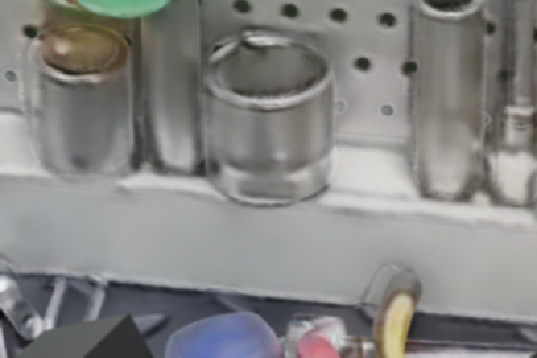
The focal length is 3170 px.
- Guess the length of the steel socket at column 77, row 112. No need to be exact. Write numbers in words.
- Two inches
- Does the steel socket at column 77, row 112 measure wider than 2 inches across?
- No
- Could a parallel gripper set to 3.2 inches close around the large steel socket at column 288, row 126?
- Yes
